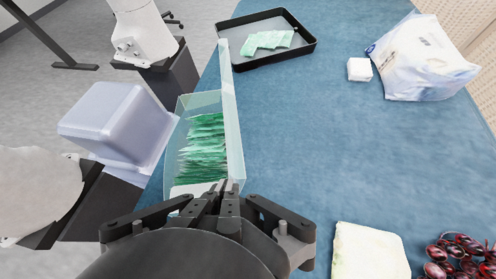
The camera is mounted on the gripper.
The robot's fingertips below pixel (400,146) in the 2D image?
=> Yep.
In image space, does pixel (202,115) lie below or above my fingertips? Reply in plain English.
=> Pixel (202,115) appears above the fingertips in the frame.
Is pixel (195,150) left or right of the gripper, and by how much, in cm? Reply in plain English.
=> The sideways correction needed to align the end effector with pixel (195,150) is 7.7 cm to the left.
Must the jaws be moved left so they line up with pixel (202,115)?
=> yep
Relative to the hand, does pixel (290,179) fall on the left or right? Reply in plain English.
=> Relative to the gripper, pixel (290,179) is on the right.
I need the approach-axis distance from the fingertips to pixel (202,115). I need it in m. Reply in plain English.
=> Only counting the approach direction, pixel (202,115) is forward of the fingertip plane by 0.199 m.
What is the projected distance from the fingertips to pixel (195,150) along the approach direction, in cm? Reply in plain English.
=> Measured along the approach axis, the fingertips are short of pixel (195,150) by 14.9 cm.
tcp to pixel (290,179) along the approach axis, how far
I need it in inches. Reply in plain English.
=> Looking down the gripper's axis, the fingertips are behind pixel (290,179) by 6.3 in.
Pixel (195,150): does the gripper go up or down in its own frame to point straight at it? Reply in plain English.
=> For pointing at pixel (195,150), the required vertical shift in the tool frame is up.
